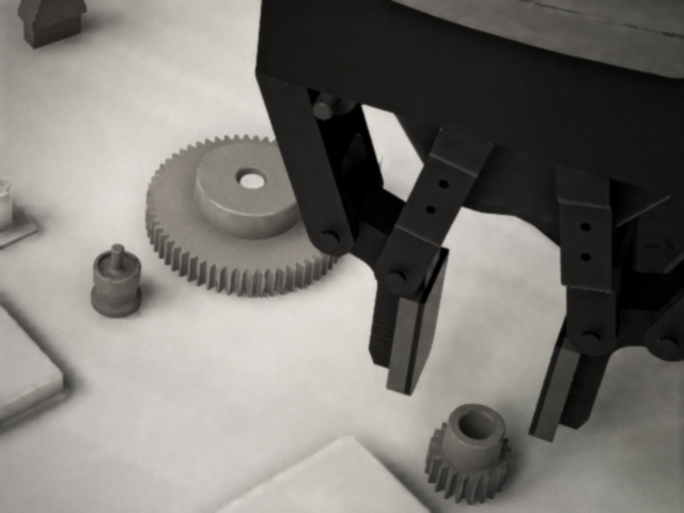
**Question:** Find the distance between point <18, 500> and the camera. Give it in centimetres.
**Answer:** 47.0 cm

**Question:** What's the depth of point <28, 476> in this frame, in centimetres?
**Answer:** 47.6 cm

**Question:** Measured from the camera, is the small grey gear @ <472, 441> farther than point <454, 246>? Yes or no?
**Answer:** no

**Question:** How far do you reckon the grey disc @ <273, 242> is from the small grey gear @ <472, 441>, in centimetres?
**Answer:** 9.9 cm

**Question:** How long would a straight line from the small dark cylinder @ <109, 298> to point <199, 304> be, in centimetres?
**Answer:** 2.8 cm

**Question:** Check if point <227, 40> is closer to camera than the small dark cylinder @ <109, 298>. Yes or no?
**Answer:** no

